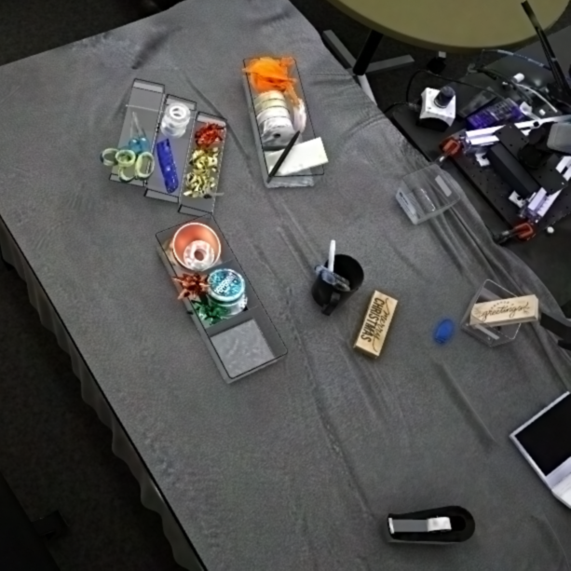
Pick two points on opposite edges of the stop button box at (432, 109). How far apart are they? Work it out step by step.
Real size ≈ 10.4 cm
Edges: (410, 109), (455, 109)
Size in the image = 455 − 410 = 45 px
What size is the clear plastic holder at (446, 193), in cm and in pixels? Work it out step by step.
Real size ≈ 11.8 cm
Edges: (402, 208), (447, 177)
Size in the image = √((447 − 402)² + (208 − 177)²) = 55 px
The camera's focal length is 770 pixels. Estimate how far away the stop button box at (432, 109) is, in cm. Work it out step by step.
Depth = focal length × real size / size in the image = 770 × 10.4 / 45 = 178.0 cm
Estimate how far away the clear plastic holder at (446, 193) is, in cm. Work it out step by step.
Depth = focal length × real size / size in the image = 770 × 11.8 / 55 = 165.2 cm
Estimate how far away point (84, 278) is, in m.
1.540
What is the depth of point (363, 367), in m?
1.544
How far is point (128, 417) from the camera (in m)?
1.418
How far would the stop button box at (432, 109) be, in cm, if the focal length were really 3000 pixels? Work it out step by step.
Depth = focal length × real size / size in the image = 3000 × 10.4 / 45 = 693.3 cm
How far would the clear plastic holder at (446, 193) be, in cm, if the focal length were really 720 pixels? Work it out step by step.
Depth = focal length × real size / size in the image = 720 × 11.8 / 55 = 154.5 cm
